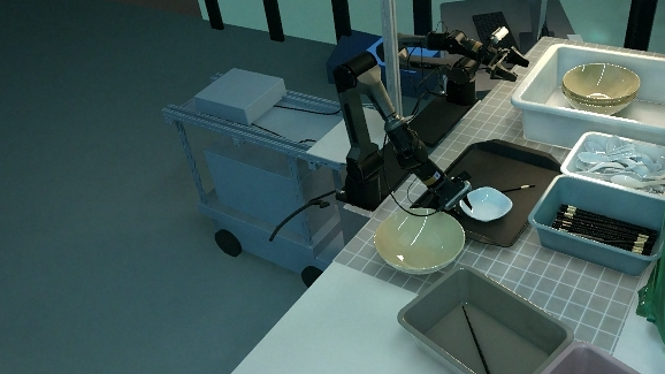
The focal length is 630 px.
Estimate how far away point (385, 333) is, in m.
1.431
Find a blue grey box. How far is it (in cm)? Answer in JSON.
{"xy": [549, 200], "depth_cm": 160.5}
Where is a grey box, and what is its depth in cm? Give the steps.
Pixel: (506, 321)
Endpoints: (428, 286), (541, 372)
Size in the image = √((541 − 428)² + (372 − 286)²) = 142 px
Physical size ≈ 30.3 cm
Depth = focal length × physical size ÷ size in the image = 630 × 30.3 ÷ 142 = 134.4 cm
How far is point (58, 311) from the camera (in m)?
2.678
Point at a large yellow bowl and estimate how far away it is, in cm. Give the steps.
Pixel: (440, 234)
Endpoints: (374, 242), (464, 242)
Size in the image = 464 − 374 = 90 px
Physical size ≈ 22.0 cm
Depth = focal length × physical size ÷ size in the image = 630 × 22.0 ÷ 90 = 154.0 cm
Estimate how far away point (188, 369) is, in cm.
235.5
